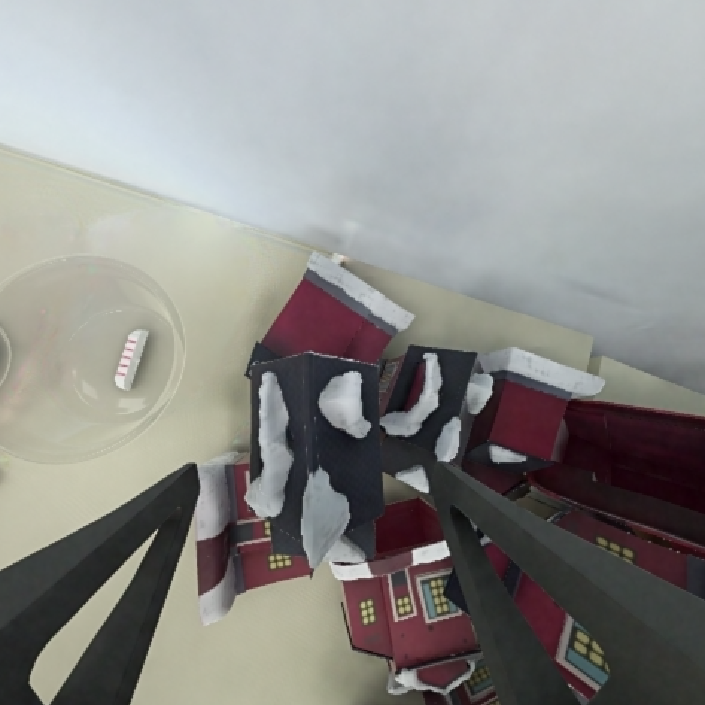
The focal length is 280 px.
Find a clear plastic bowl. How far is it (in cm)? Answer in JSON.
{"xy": [48, 334], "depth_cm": 23.1}
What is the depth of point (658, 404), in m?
0.266
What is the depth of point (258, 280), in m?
0.270
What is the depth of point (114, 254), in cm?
26.4
